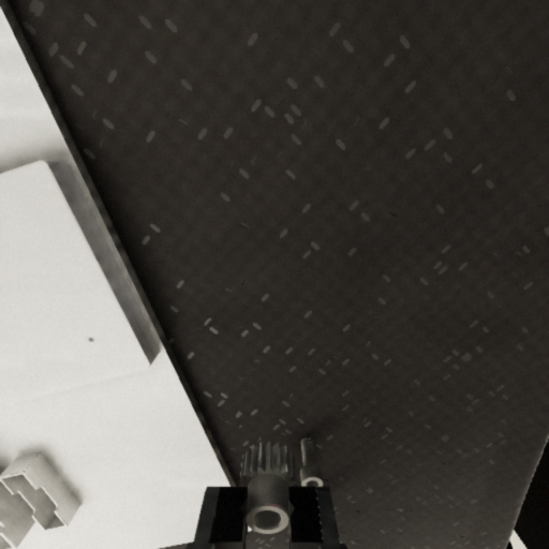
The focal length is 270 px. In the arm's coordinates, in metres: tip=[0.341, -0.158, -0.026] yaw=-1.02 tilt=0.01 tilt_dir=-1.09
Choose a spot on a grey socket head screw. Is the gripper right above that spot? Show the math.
Grey socket head screw: pixel (309, 460)
Where the gripper would land: (270, 369)
Gap right in the picture ≈ 0.024 m
Gap up in the picture ≈ -0.055 m
Picture right, in the arm's axes = (cos(yaw), sin(yaw)) = (cos(-1.02), sin(-1.02)) = (0.523, -0.852)
Picture up, in the arm's axes = (-sin(yaw), cos(yaw)) = (0.852, 0.523)
Move = gap right × picture right + gap up × picture up = 0.024 × (0.523, -0.852) + (-0.055) × (0.852, 0.523) = (-0.034, -0.049) m
Goal = tip + move = (0.341, -0.158) + (-0.034, -0.049) = (0.307, -0.207) m
Distance to move = √((-0.034)² + (-0.049)²) = 0.060 m
Lined up (within 0.02 m)? 0.060 ≥ 0.02, so no
